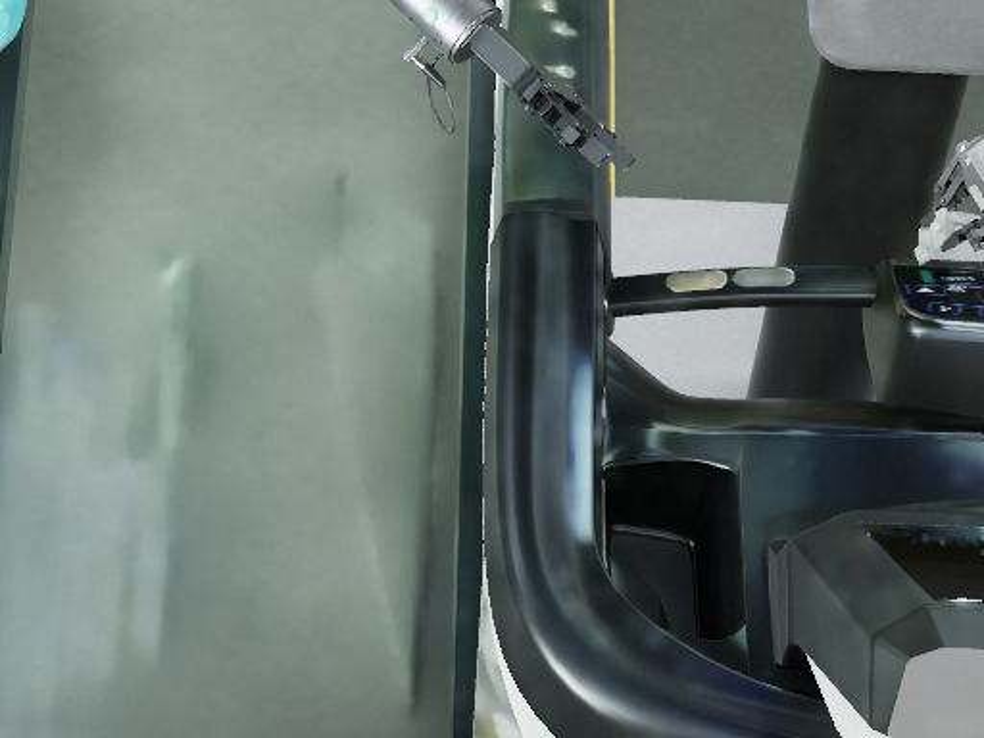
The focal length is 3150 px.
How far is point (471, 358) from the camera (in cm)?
358.6
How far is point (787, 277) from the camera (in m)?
2.551
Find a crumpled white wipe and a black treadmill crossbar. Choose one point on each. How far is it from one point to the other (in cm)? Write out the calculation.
Crumpled white wipe: pixel (944, 218), depth ≈ 239.2 cm
Black treadmill crossbar: pixel (831, 287), depth ≈ 254.0 cm
Gap across the image ≈ 8.5 cm
Depth gap = 254.0 − 239.2 = 14.8 cm
Distance = √(gap across the image² + depth gap²) = √(8.5² + 14.8²) = 17.1 cm
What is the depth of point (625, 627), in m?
2.307
